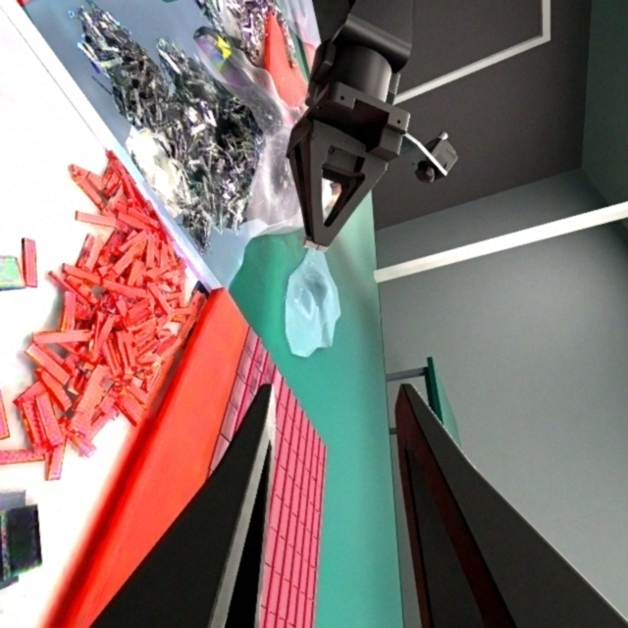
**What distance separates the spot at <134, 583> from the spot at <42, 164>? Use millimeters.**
288

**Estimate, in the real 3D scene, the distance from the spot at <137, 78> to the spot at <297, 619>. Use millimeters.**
548

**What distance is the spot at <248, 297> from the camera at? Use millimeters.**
509

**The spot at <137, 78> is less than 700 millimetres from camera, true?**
yep

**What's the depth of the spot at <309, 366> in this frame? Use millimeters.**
644

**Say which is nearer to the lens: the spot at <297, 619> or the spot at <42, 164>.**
spot at <42, 164>

